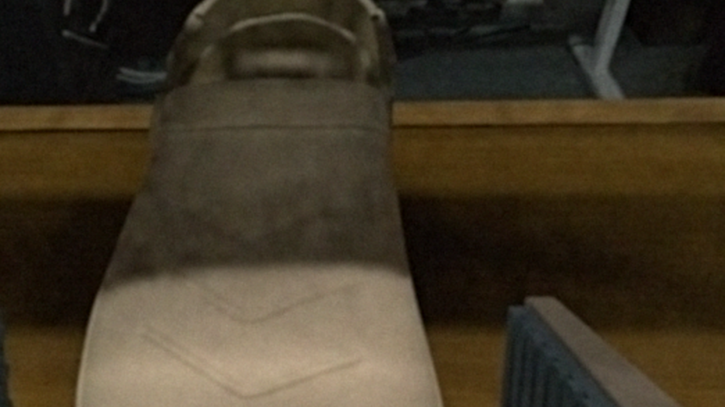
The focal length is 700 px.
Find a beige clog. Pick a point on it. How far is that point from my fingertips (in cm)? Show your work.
Where the fingertips would meet: pixel (259, 330), depth: about 11.6 cm
Beige clog: pixel (292, 263), depth: about 18.2 cm
Ahead = object depth - fingertip depth = 18.2 - 11.6 = 6.6 cm
Right of the fingertips: about 0.7 cm
Down from the fingertips: about -0.5 cm
Straight-line distance = sqrt(ahead^2 + right^2 + down^2) = sqrt(6.6^2 + 0.7^2 + (-0.5)^2) = 6.7 cm
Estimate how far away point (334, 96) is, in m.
0.19
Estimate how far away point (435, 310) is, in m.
0.26
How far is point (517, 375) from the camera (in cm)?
9.8
